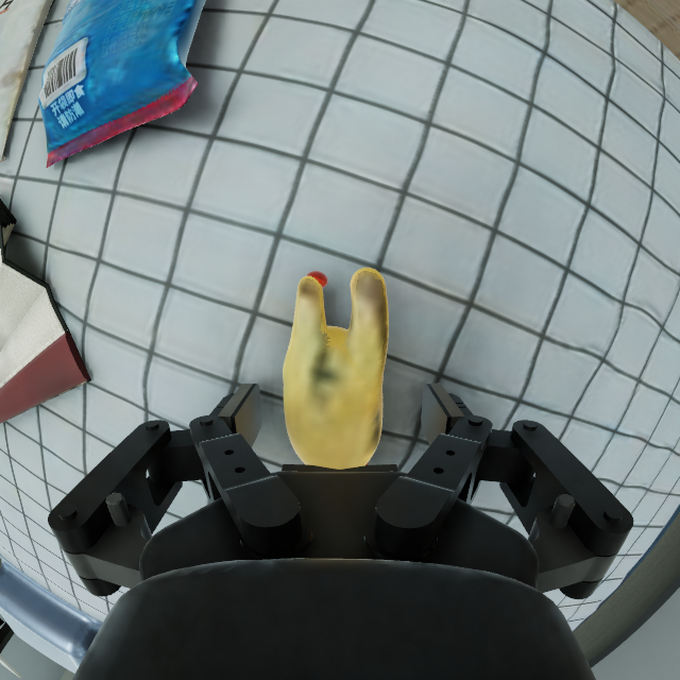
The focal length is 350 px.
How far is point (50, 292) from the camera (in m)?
0.153
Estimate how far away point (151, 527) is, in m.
0.084
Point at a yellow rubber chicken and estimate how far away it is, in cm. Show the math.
Pixel: (352, 394)
Opposite edges: (283, 363), (383, 370)
Apparent size = √((383 - 283)² + (370 - 363)²) = 100 px
True size ≈ 4.0 cm
Depth = focal length · true size / apparent size = 350 · 4.0 / 100 = 14.0 cm
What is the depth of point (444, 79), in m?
0.130
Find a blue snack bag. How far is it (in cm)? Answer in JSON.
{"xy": [145, 74], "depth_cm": 10.1}
